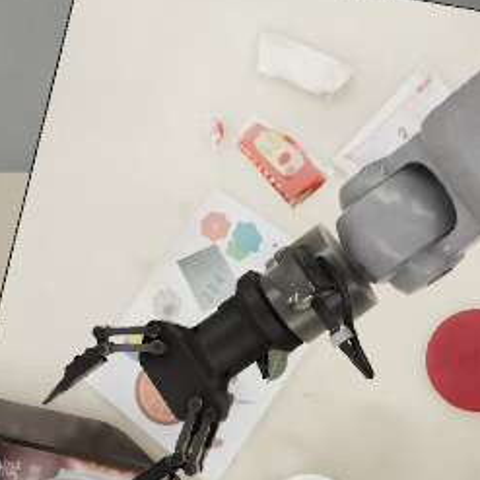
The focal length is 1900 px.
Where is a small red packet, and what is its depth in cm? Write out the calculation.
Location: (255, 138)
Endpoints: (246, 122), (315, 192)
Apparent span = √((315 − 246)² + (192 − 122)²) = 98 px
Actual span ≈ 8.8 cm
Depth = focal length × actual span / apparent span = 1900 × 8.8 / 98 = 170.6 cm
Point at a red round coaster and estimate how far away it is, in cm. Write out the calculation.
Location: (467, 348)
Endpoints: (477, 308), (477, 411)
Apparent span = 411 − 308 = 103 px
Actual span ≈ 8.9 cm
Depth = focal length × actual span / apparent span = 1900 × 8.9 / 103 = 164.2 cm
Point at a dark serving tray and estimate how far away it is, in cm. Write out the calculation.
Location: (10, 416)
Endpoints: (25, 446), (33, 406)
Apparent span = √((33 − 25)² + (446 − 406)²) = 41 px
Actual span ≈ 3.5 cm
Depth = focal length × actual span / apparent span = 1900 × 3.5 / 41 = 162.2 cm
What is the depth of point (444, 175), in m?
1.366
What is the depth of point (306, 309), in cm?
140.3
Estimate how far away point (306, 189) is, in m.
1.673
